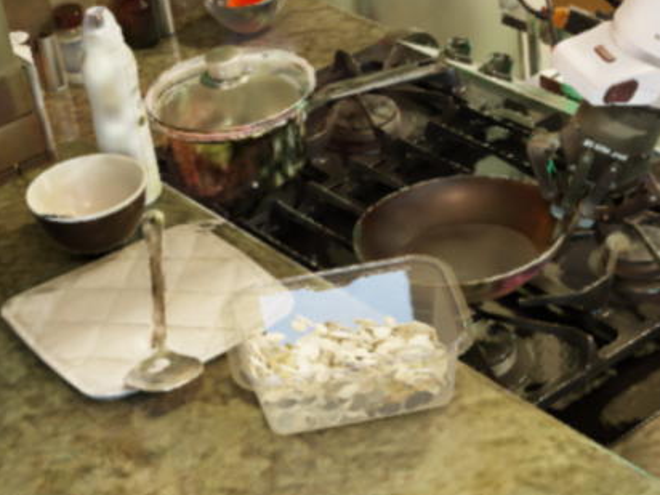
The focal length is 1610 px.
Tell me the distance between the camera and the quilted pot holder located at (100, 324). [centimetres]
approximately 140 cm

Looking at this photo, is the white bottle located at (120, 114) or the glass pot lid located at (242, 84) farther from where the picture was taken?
the glass pot lid

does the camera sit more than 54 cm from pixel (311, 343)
yes

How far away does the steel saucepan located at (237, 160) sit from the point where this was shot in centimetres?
approximately 173 cm

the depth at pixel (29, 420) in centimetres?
approximately 132 cm

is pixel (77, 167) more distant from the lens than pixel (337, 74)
no

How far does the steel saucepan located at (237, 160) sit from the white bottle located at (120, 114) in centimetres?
approximately 24 cm

